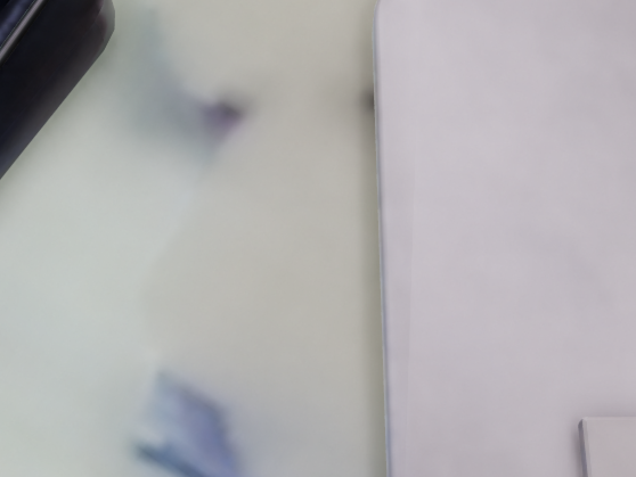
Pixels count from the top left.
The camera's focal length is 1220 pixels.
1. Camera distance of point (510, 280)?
The camera is 277 mm from point (510, 280).
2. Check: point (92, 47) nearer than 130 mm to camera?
no
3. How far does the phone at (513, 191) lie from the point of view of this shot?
Estimated at 286 mm.
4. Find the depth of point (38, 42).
About 296 mm from the camera.
